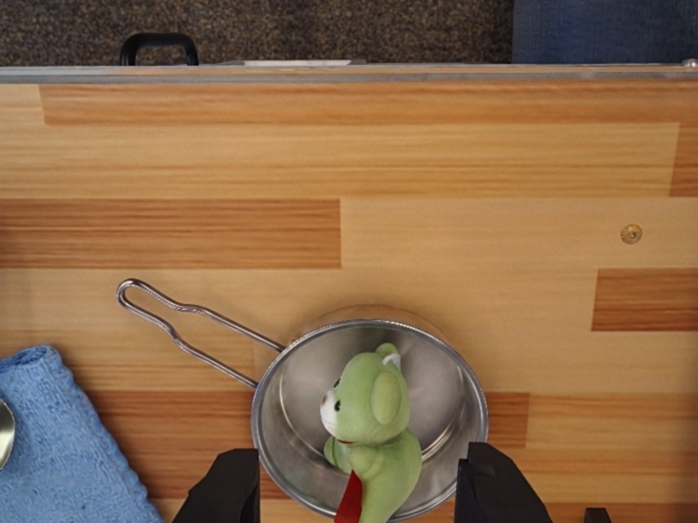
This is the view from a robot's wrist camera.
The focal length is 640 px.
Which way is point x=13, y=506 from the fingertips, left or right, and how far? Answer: Left: 6.5 in
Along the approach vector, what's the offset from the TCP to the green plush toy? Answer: 2.4 in
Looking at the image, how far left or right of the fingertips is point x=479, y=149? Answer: Right: 1.8 in
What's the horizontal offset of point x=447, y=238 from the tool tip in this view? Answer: Right: 1.4 in
